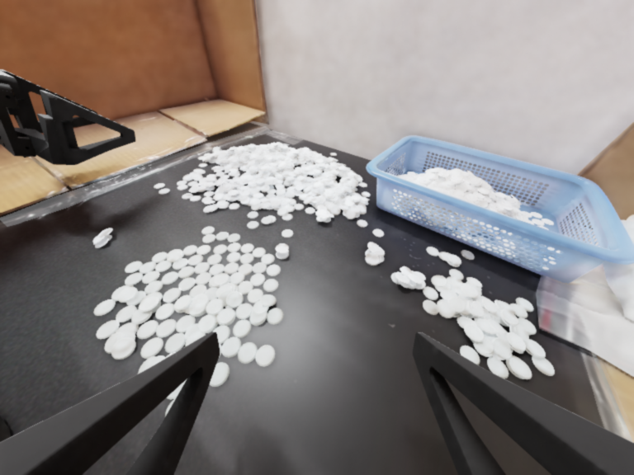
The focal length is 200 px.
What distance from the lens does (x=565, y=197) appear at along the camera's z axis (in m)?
0.303

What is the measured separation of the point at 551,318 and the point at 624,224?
140mm

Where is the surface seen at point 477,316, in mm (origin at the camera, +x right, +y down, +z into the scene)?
(156, 77, 192)

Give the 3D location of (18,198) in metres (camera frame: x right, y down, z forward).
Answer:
(-0.408, -0.054, 0.269)

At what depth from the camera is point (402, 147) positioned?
1.152ft

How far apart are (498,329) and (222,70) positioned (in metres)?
0.749

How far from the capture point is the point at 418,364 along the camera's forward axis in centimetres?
9.6

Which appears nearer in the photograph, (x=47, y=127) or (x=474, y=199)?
(x=47, y=127)

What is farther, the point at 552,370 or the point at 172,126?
the point at 172,126

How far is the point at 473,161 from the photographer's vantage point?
1.142ft

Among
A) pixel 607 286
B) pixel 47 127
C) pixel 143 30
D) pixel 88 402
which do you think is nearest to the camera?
pixel 88 402

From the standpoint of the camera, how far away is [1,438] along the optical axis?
0.120m

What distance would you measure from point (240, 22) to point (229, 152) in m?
0.299

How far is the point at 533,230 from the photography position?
0.196m

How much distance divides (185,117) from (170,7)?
8.39 inches

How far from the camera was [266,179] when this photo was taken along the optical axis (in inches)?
13.47

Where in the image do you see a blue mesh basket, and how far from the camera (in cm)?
(555, 209), 31.5 cm

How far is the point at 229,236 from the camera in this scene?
0.254 metres
